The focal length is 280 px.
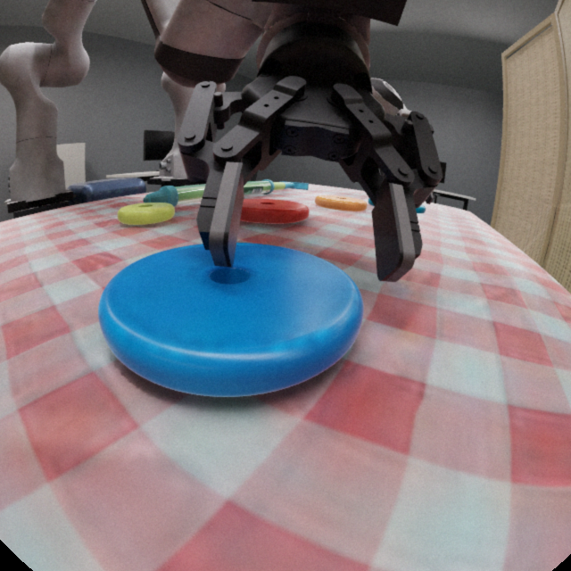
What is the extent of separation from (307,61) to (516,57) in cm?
169.6

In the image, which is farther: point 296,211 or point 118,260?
point 296,211

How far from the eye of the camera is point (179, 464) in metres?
0.052

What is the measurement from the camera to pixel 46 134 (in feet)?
1.260

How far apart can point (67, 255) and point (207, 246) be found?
14.7 centimetres

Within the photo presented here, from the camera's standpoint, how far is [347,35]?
0.126 m

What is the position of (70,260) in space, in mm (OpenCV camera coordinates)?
(-154, -14, 155)

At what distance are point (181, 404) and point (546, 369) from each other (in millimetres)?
138

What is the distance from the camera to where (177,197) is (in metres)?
0.337

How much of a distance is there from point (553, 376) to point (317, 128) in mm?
155

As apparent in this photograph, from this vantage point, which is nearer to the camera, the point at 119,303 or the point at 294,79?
the point at 119,303

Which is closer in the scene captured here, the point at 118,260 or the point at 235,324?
the point at 235,324

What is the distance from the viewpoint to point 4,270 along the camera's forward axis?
0.421 ft

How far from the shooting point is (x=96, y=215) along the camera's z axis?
0.310 m

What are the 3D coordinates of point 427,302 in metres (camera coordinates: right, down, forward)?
(0.076, 0.010, 0.134)

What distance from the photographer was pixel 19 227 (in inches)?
9.53

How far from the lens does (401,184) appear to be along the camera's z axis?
0.107 meters
